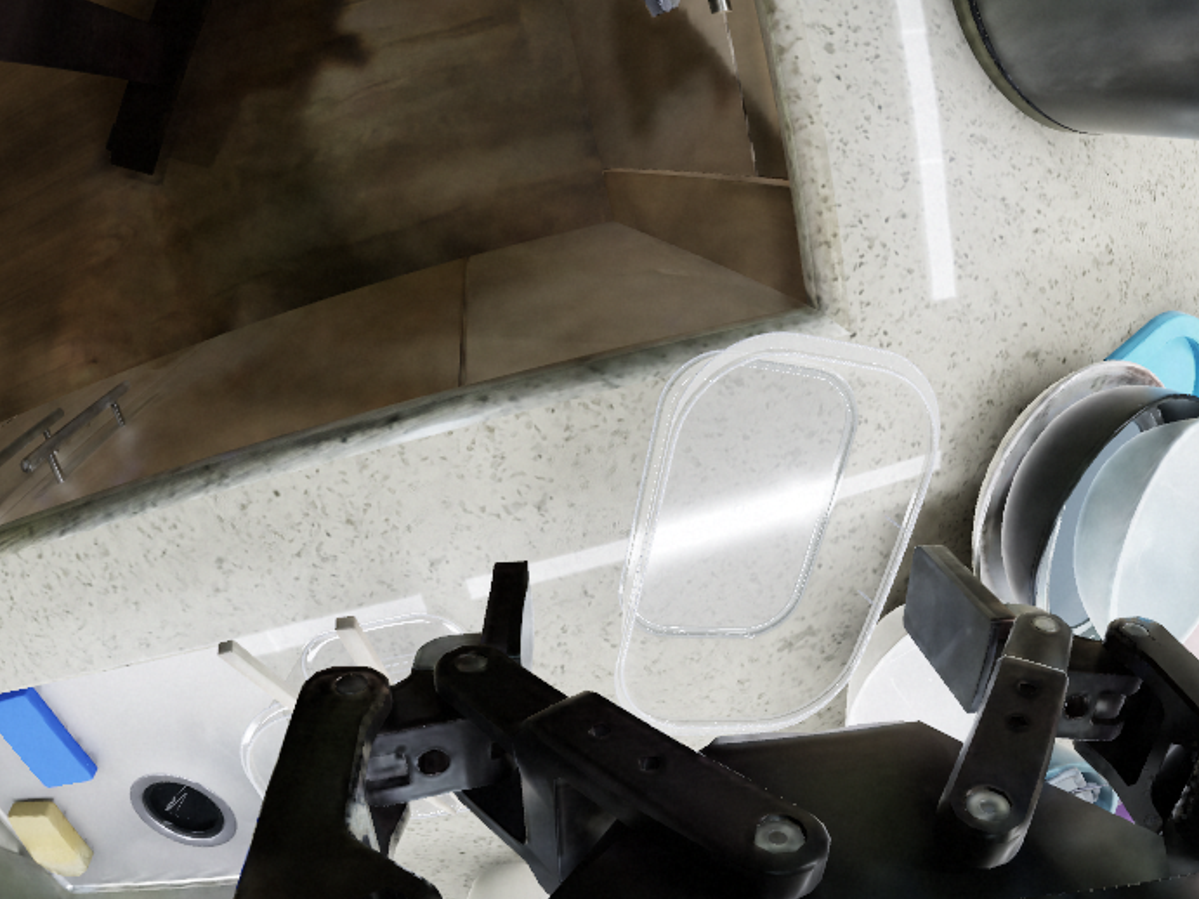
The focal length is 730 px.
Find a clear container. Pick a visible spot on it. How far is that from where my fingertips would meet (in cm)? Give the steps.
Where the fingertips would meet: at (717, 569), depth ≈ 17.0 cm
Clear container: at (778, 616), depth ≈ 39.6 cm
Ahead = object depth - fingertip depth = 39.6 - 17.0 = 22.6 cm
Right of the fingertips ≈ 7.7 cm
Down from the fingertips ≈ 5.8 cm
Total distance = √(ahead² + right² + down²) = √(22.6² + 7.7² + 5.8²) = 24.6 cm
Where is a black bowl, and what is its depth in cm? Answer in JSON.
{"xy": [1069, 434], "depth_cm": 32.1}
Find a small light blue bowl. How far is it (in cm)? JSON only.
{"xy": [1177, 552], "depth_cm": 35.6}
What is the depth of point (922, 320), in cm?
33.8
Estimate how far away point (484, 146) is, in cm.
104.7
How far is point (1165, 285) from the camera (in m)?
0.351
